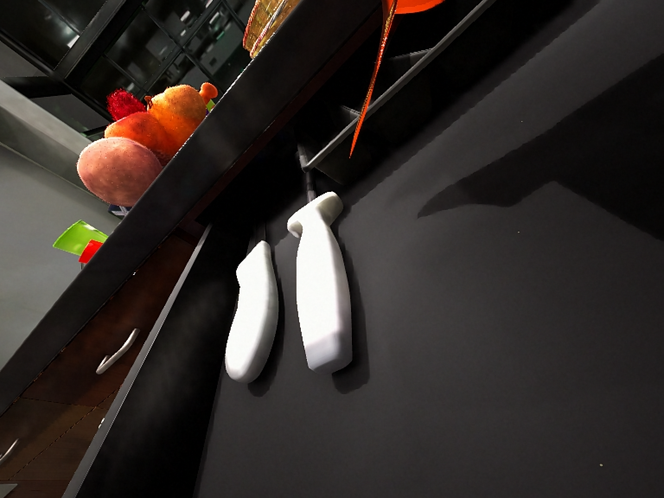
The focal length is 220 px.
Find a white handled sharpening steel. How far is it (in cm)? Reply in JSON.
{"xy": [334, 336], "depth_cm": 9.5}
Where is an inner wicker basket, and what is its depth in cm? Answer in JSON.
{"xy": [260, 16], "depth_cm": 41.0}
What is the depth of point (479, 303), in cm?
8.4
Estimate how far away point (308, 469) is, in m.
0.09
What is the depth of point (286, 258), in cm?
20.6
